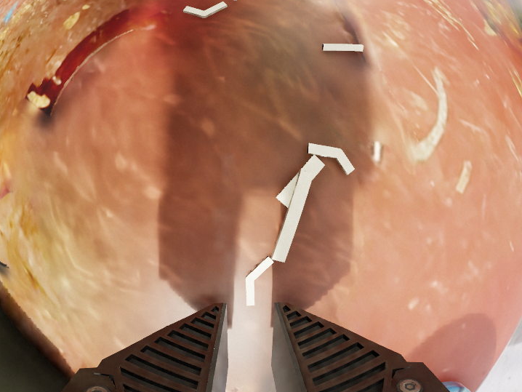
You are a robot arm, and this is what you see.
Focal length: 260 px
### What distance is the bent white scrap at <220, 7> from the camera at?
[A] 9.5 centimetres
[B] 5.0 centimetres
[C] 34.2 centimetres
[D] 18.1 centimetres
[A] 9.5 centimetres

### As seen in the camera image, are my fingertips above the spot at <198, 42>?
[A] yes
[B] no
[B] no

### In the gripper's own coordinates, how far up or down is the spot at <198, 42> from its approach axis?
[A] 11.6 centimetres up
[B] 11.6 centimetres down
[A] 11.6 centimetres up

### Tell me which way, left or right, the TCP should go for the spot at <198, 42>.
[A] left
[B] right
[A] left

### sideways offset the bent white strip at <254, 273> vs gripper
0.2 centimetres to the right

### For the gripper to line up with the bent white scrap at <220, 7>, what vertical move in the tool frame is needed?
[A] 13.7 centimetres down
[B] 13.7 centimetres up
[B] 13.7 centimetres up

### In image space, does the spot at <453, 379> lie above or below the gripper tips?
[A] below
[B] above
[A] below

